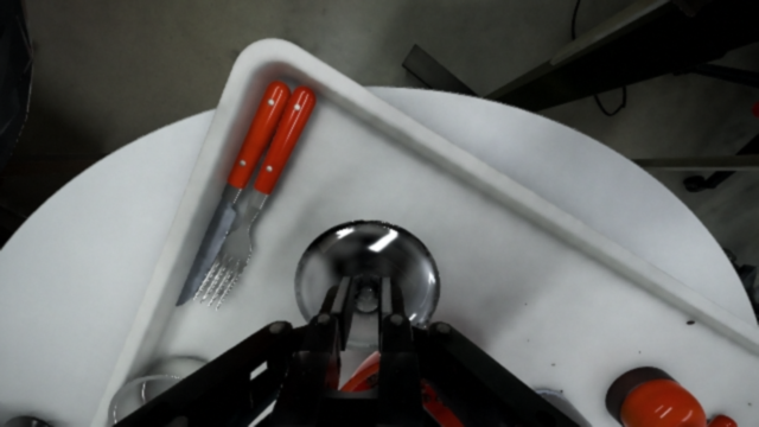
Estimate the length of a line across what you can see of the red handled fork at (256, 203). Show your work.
Real size ≈ 19.3 cm
Opposite edges: (207, 305), (312, 90)
Apparent size = sqrt((312 - 207)^2 + (305 - 90)^2) = 239 px
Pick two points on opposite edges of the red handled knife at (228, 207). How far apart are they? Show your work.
Real size ≈ 19.9 cm
Opposite edges: (189, 299), (283, 81)
Apparent size = sqrt((283 - 189)^2 + (299 - 81)^2) = 237 px
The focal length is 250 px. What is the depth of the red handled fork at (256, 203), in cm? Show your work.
Depth = focal length * real size / apparent size = 250 * 19.3 / 239 = 20.2 cm
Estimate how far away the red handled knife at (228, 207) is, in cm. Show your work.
Depth = focal length * real size / apparent size = 250 * 19.9 / 237 = 21.0 cm
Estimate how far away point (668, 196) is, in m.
0.219
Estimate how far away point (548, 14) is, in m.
0.818
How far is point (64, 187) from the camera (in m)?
0.203
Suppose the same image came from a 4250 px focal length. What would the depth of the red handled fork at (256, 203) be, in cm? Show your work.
Depth = focal length * real size / apparent size = 4250 * 19.3 / 239 = 343.2 cm
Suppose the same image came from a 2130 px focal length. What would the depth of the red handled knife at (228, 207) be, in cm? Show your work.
Depth = focal length * real size / apparent size = 2130 * 19.9 / 237 = 178.8 cm
